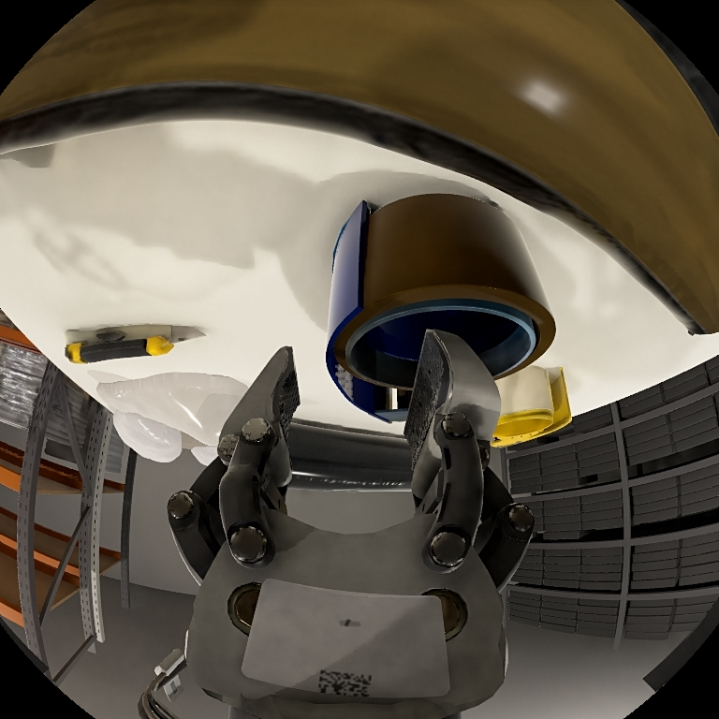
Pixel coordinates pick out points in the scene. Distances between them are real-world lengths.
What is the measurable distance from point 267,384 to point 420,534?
0.069 meters

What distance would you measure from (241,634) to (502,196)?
0.546 feet

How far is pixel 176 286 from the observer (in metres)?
0.166

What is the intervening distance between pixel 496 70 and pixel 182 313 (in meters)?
0.222

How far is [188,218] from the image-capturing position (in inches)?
4.71

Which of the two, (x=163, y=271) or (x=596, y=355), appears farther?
(x=596, y=355)

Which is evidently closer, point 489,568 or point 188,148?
point 489,568

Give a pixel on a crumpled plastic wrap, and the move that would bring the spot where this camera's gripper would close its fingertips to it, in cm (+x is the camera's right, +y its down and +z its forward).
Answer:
(140,418), offset (-33.4, 9.3, 25.2)

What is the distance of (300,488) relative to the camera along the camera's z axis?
0.443m

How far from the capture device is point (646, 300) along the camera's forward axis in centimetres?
15.6

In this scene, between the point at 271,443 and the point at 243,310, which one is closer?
the point at 271,443

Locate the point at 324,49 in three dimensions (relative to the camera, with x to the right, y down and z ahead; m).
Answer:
(-0.006, -0.051, 0.032)

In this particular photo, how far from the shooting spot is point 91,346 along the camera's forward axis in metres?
0.195

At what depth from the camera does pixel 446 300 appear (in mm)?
90

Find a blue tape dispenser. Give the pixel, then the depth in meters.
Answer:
(349, 252), 0.111 meters

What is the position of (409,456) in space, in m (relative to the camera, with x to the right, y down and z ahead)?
(0.090, 0.174, 0.528)

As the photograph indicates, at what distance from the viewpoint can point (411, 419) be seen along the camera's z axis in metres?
0.125

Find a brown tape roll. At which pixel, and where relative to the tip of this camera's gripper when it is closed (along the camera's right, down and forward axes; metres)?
(404, 252), offset (0.016, -0.031, -0.038)

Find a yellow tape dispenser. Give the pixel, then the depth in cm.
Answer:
[542, 422], 28.5 cm

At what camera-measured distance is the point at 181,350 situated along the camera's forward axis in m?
0.249

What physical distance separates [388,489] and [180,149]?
0.543 m
